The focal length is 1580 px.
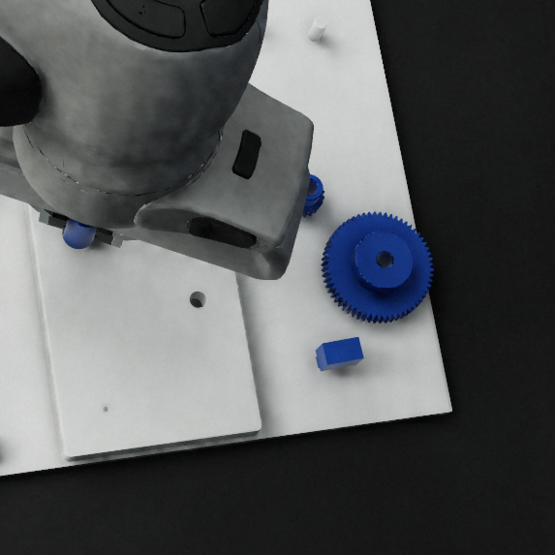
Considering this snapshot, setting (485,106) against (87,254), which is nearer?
(87,254)

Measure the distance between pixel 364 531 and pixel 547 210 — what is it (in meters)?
0.22

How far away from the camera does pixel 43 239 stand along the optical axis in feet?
2.76

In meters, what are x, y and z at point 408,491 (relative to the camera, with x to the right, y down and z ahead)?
(0.072, 0.118, 0.867)

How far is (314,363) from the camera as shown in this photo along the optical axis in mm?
869

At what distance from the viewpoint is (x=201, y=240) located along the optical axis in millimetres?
755

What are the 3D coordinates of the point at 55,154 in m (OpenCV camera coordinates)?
(-0.091, -0.050, 0.648)

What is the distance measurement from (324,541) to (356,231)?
173 millimetres

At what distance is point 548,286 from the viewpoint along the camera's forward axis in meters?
0.92

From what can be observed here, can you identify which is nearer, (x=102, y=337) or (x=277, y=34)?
(x=102, y=337)

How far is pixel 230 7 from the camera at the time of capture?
1.824 ft

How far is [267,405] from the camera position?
2.813 ft

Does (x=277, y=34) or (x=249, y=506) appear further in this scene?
(x=277, y=34)

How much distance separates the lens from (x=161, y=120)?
1.915ft

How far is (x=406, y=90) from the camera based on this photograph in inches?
36.76

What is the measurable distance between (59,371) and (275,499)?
0.14 metres

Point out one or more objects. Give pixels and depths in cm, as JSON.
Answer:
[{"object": "large blue toothed disc", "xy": [388, 248], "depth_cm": 87.5}]

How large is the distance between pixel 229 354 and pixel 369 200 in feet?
0.42
